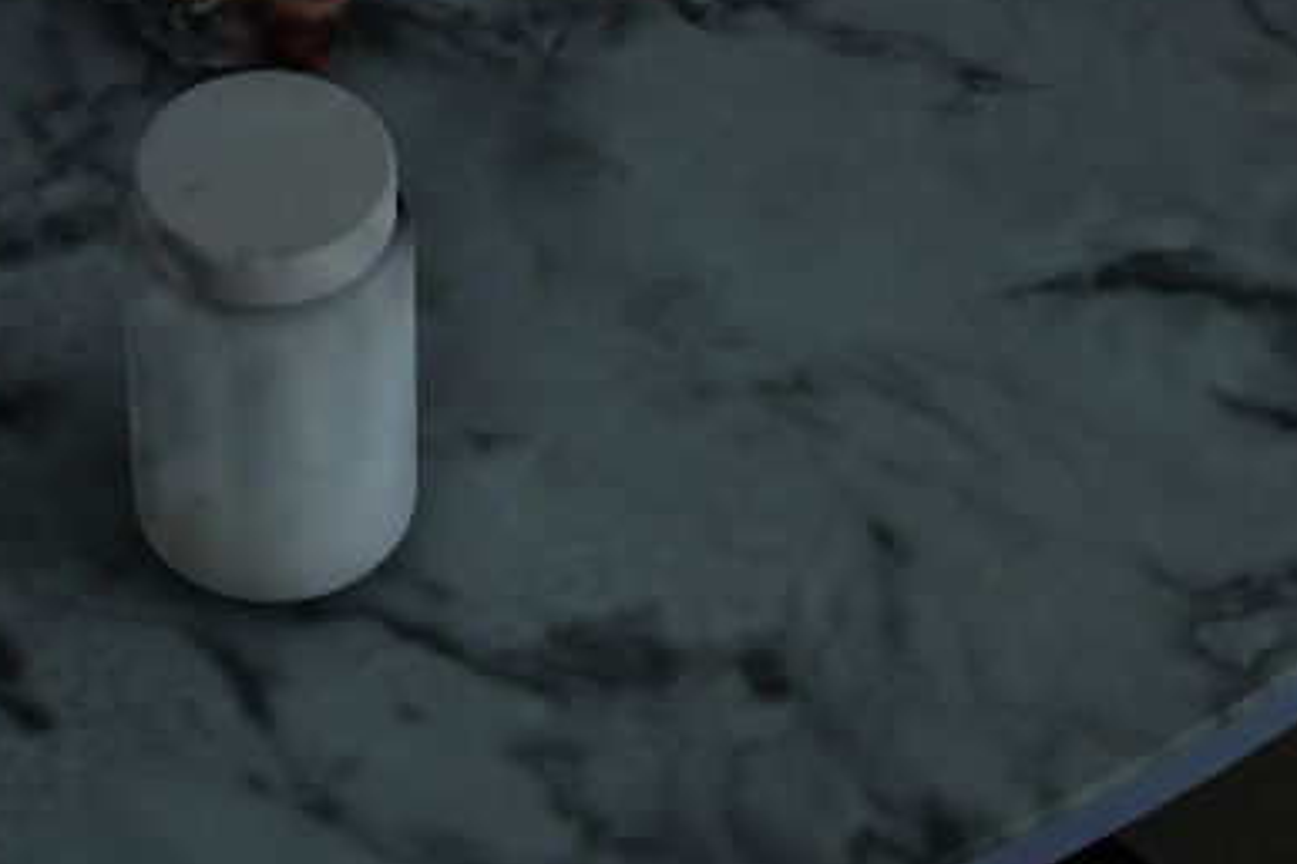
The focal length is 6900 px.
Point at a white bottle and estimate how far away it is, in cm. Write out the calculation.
Pixel: (246, 435)
Endpoints: (127, 397), (415, 389)
Span in the image = sqrt((415 - 127)^2 + (397 - 389)^2) = 288 px
Real span: about 5.3 cm
Distance = focal length * real span / span in the image = 6900 * 5.3 / 288 = 127.0 cm
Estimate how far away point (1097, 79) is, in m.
1.378
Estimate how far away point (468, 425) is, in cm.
131.4
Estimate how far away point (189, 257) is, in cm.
121.7
